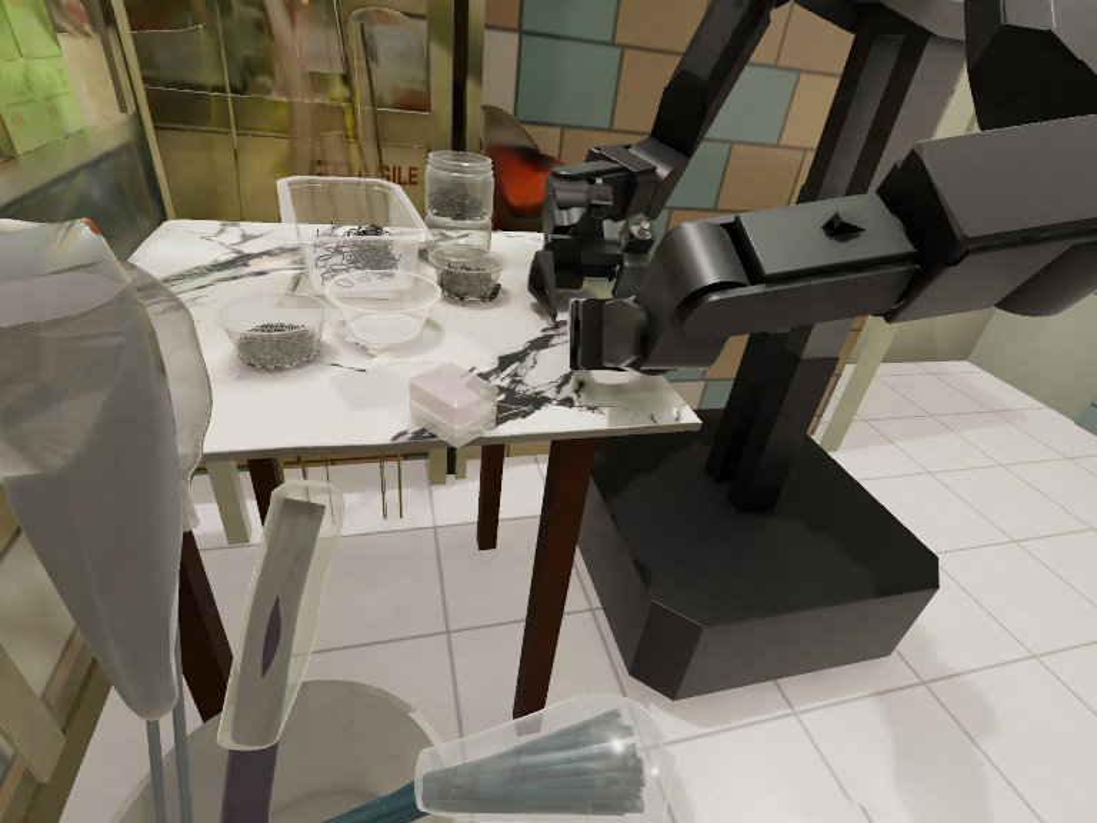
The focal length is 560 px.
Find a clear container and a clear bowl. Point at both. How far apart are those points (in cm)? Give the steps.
Clear container: at (472, 189), depth: about 74.6 cm
Clear bowl: at (386, 297), depth: about 65.2 cm
Difference in the image plane: about 18.5 cm
Depth difference = 74.6 - 65.2 = 9.4 cm
Distance = sqrt(difference in the image plane^2 + depth difference^2) = sqrt(18.5^2 + 9.4^2) = 20.8 cm
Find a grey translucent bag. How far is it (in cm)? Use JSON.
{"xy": [76, 415], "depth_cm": 29.7}
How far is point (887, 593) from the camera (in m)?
0.988
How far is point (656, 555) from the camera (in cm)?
100.3
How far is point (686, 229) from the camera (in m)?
0.389
